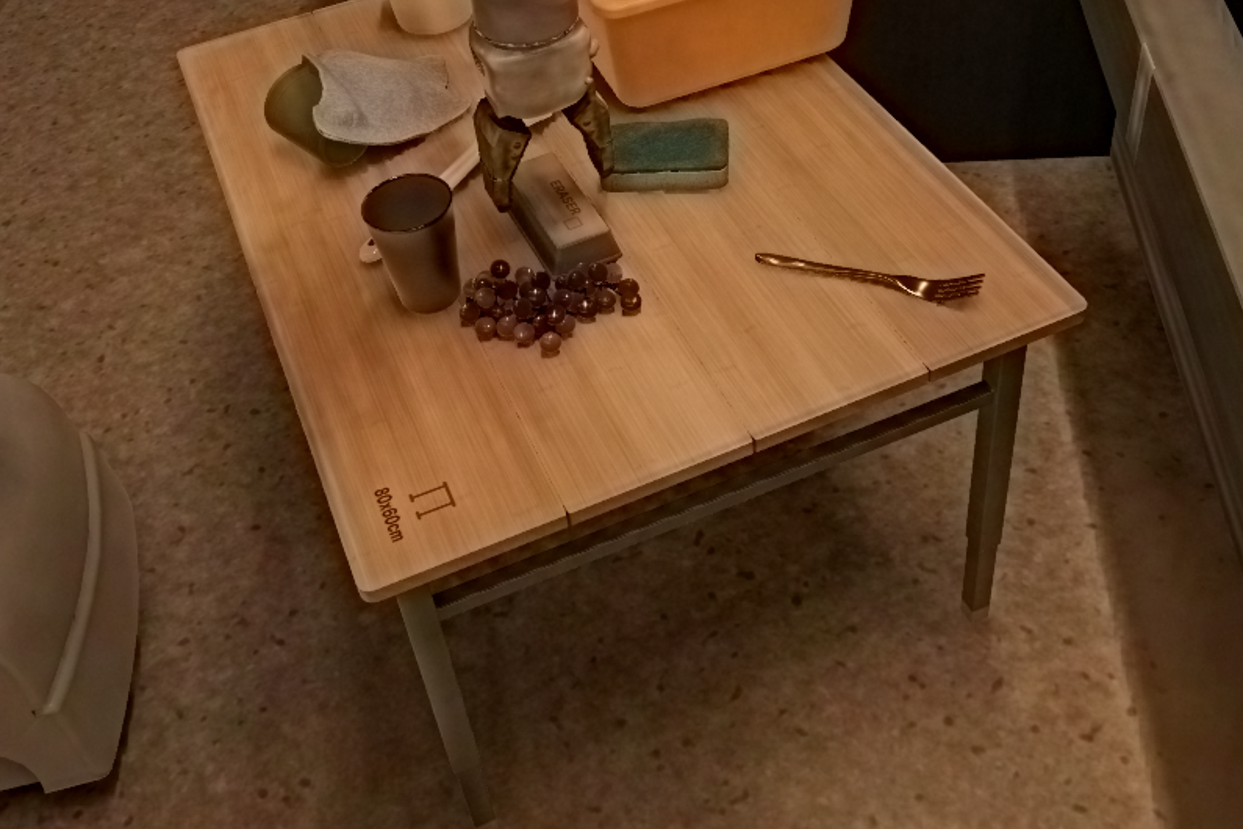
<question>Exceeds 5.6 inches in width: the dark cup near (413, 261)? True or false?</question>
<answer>false</answer>
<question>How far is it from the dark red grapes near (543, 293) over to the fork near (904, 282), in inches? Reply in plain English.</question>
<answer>Looks like 11.3 inches.</answer>
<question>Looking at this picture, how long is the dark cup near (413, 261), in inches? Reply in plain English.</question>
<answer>Best guess, 4.5 inches.</answer>
